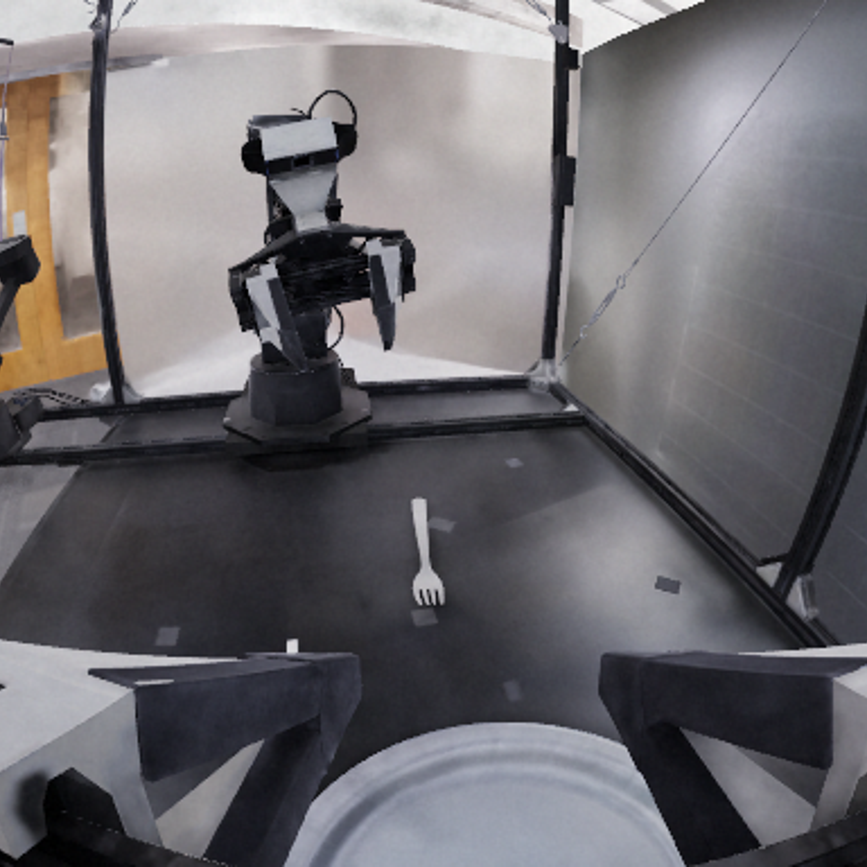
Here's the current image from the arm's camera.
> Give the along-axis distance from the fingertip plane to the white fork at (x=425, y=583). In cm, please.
Approximately 34 cm.
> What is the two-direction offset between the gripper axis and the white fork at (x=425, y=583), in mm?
Left: 37 mm; down: 81 mm.
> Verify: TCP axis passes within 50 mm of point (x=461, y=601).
No.
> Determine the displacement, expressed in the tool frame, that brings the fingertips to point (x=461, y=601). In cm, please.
Left: 1 cm; down: 9 cm; forward: 32 cm.
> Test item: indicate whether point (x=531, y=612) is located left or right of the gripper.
Right.
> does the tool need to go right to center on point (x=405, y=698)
No.
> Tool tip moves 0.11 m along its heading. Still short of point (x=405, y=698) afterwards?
Yes.
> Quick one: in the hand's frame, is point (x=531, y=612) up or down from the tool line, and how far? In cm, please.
Down: 10 cm.
